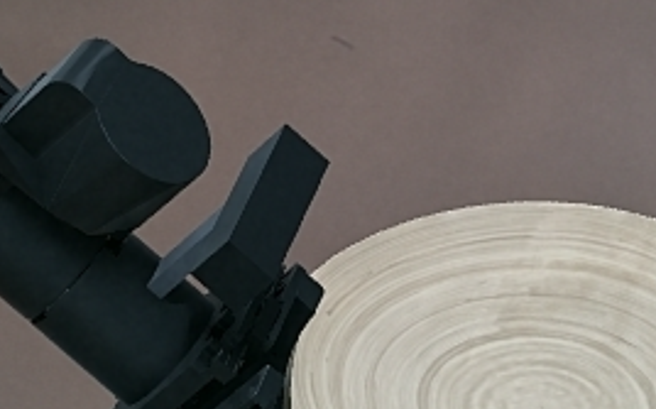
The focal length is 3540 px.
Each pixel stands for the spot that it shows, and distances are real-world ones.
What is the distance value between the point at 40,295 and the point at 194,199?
0.646 metres

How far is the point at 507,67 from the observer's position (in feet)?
7.327

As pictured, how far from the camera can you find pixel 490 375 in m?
1.955

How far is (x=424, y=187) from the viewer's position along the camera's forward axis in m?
2.125

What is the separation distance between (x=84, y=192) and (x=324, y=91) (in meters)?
0.790

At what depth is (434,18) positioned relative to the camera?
2.280 meters

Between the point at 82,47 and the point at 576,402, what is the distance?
579 mm

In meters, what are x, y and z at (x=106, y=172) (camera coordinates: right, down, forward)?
(-0.088, -0.013, 1.416)

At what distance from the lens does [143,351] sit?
1.475 m

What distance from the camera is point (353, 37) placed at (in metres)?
2.259

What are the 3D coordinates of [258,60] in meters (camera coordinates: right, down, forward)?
(-0.044, -0.091, 2.237)

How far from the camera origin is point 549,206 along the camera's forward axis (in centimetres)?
203.2

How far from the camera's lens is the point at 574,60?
7.353ft

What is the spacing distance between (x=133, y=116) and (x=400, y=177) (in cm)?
72.0

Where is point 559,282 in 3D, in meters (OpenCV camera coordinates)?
(0.131, 0.044, 2.009)

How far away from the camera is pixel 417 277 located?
200.3 cm
